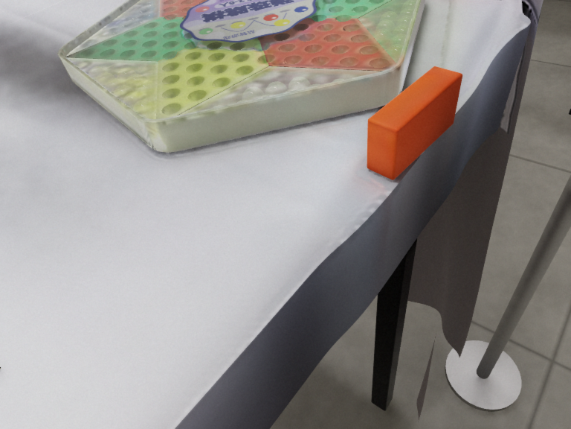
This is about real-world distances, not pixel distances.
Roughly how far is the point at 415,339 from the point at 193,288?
845 mm

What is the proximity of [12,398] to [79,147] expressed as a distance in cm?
15.3

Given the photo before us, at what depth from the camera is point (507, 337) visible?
0.706 meters

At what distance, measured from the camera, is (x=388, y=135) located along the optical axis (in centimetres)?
18.5

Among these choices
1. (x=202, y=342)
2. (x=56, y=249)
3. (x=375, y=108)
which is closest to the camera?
(x=202, y=342)

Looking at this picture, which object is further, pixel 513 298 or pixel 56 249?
pixel 513 298

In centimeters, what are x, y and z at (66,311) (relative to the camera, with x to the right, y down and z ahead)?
(-9.0, 4.0, 17.3)

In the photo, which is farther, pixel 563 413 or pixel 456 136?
pixel 563 413

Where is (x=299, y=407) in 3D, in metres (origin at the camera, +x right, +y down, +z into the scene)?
(0.028, 0.391, 0.848)

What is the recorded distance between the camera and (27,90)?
0.320 meters

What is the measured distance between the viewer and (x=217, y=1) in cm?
33.3

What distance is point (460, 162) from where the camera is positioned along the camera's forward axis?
290 millimetres

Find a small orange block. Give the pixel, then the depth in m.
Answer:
(405, 136), 0.188 m

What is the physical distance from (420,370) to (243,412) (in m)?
0.793

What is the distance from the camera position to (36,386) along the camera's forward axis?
0.499 feet

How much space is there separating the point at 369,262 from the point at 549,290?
939 millimetres

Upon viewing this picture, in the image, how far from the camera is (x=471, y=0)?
33.0 centimetres

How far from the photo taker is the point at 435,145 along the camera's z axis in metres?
0.225
